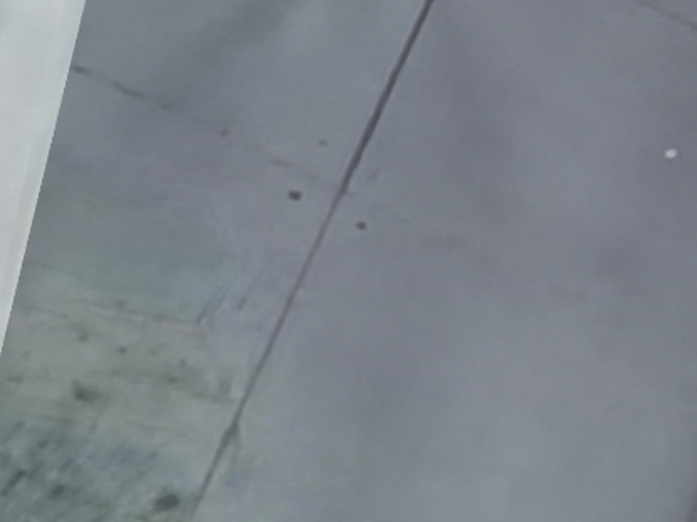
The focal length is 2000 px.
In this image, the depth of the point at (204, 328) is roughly 1.74 metres.
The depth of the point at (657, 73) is 2.03 metres.
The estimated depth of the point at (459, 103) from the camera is 1.94 metres.
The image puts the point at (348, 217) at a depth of 1.84 metres.
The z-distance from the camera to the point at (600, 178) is 1.94 metres.
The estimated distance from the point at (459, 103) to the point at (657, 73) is 0.22 metres.
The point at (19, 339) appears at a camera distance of 1.69 metres.
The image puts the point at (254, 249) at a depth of 1.80 metres.
